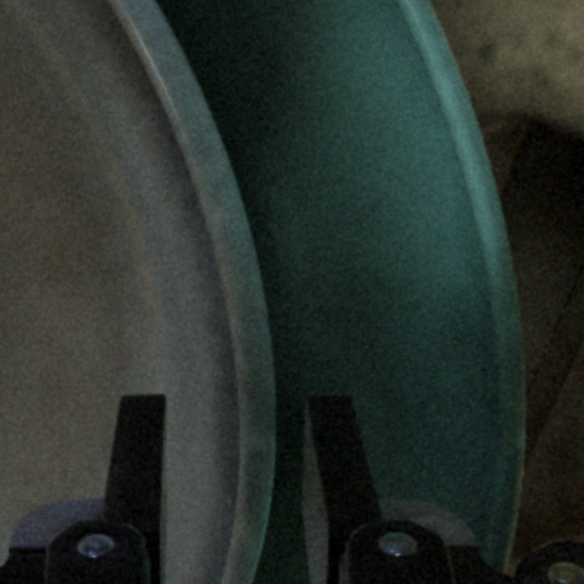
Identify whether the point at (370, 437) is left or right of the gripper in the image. Right.
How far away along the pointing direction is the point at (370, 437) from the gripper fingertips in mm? 17 mm.
